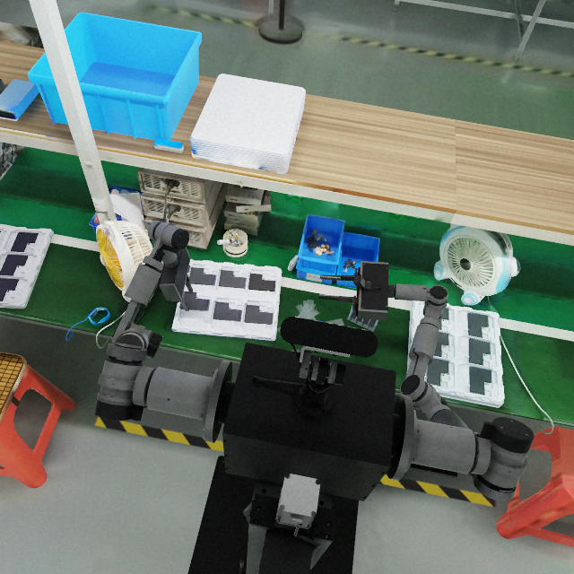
Q1. Measured from the camera, is point (485, 369) farther than point (152, 260)? Reply YES or NO.
A1. YES.

Q2. Estimate the camera's range to the red stool at (13, 365). Give it in meters.
A2. 1.80 meters.

Q3. Let me check the distance from the red stool at (13, 365) to the white tray at (224, 327). Give it in meters.
A3. 0.79 meters.

